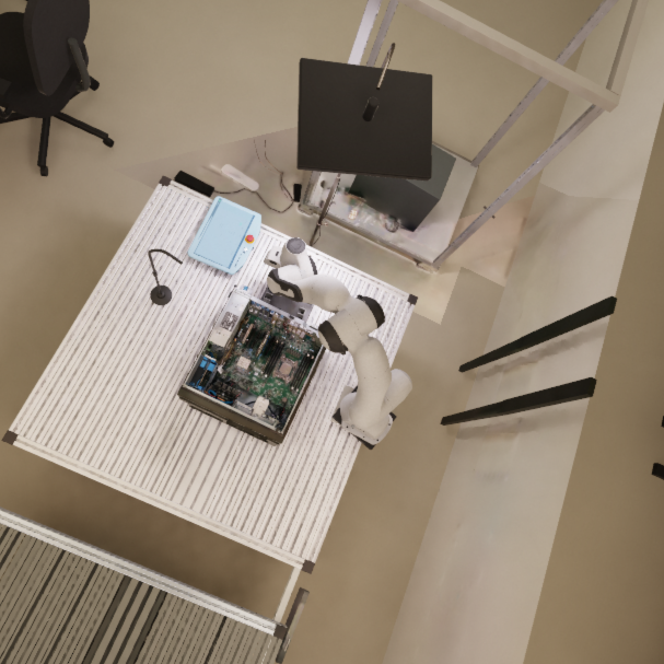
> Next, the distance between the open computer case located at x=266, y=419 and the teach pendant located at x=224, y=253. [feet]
2.3
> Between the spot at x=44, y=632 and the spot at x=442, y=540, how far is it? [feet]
5.5
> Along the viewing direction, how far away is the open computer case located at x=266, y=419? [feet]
6.8
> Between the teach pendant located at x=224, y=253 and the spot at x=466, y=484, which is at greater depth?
spot at x=466, y=484
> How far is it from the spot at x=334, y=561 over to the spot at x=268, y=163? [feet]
7.2
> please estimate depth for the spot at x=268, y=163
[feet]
10.5
